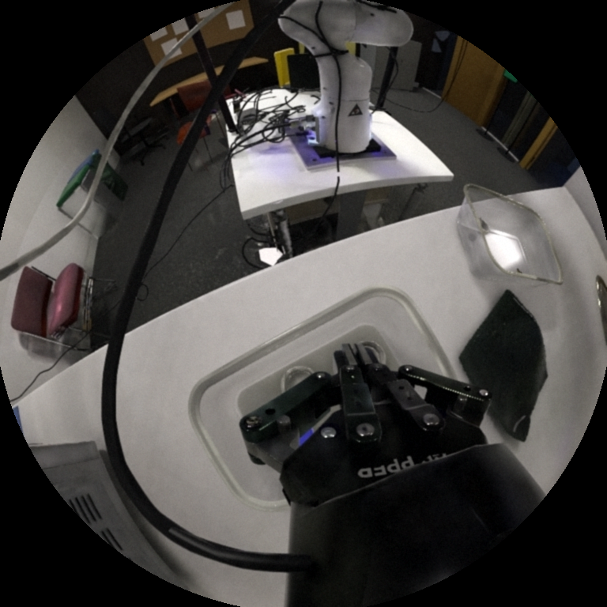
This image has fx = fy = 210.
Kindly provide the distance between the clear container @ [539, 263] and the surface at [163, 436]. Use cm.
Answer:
The surface at [163, 436] lies at a distance from the clear container @ [539, 263] of about 52.1 centimetres.
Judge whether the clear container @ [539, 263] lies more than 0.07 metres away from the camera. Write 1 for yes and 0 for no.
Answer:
1
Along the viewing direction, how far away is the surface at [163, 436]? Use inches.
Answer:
The depth of the surface at [163, 436] is 6.4 inches.
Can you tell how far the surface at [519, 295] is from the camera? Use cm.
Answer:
The camera sees the surface at [519, 295] at a depth of 17.4 centimetres.
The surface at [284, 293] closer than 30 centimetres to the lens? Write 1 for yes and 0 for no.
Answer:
1
